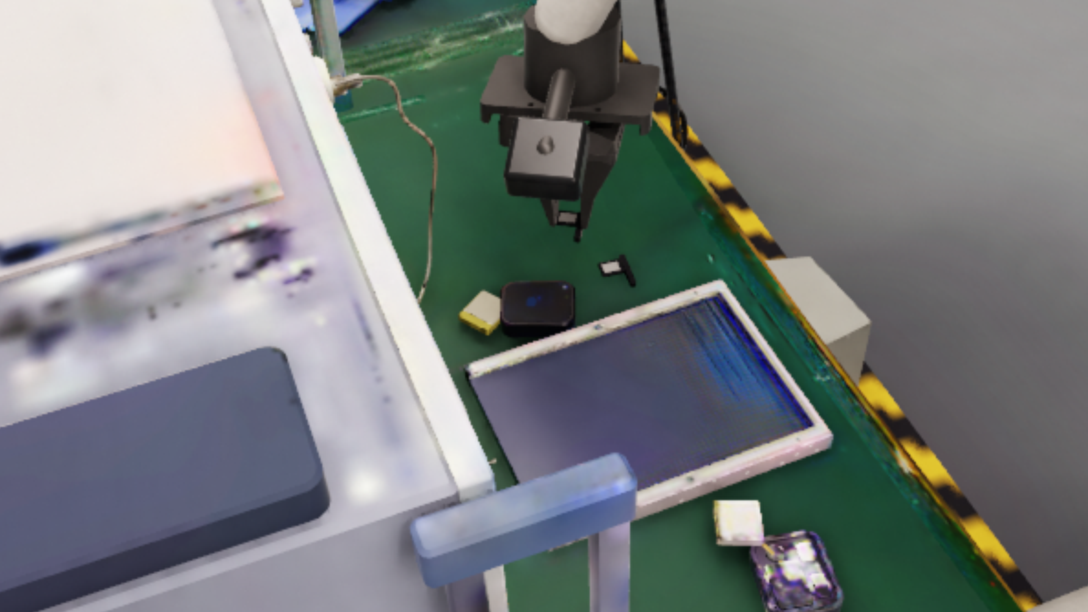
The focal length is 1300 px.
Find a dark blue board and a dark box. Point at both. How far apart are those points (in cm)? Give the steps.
Dark blue board: pixel (555, 394), depth ≈ 79.8 cm
Dark box: pixel (83, 462), depth ≈ 43.0 cm
Gap across the image ≈ 18.8 cm
Depth gap = 79.8 - 43.0 = 36.8 cm
Total distance = sqrt(gap across the image^2 + depth gap^2) = sqrt(18.8^2 + 36.8^2) = 41.3 cm
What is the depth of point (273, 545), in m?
0.42
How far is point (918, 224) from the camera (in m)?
1.90
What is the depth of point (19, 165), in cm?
56.3
